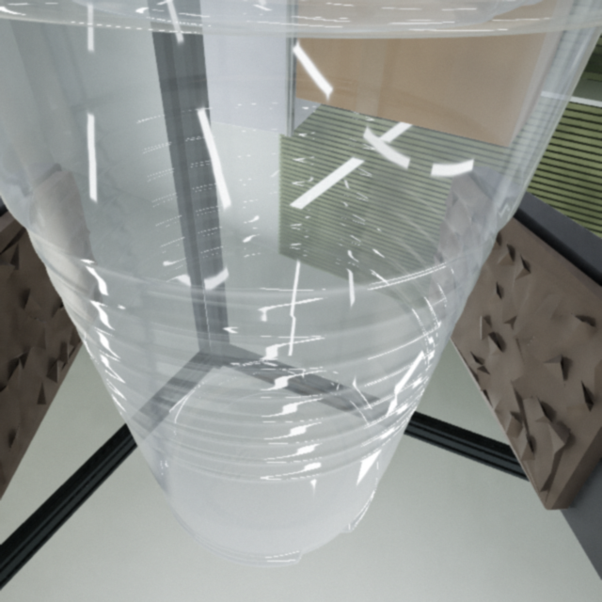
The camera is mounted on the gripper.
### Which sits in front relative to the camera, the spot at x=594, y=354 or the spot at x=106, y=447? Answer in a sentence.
The nearer one is the spot at x=594, y=354.

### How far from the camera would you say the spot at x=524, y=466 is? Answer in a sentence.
That's 56 mm.

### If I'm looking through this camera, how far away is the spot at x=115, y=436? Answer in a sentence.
The spot at x=115, y=436 sits about 1336 mm away.

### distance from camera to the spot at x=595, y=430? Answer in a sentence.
It's 44 mm away.

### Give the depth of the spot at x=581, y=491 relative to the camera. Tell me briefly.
Looks like 49 mm.

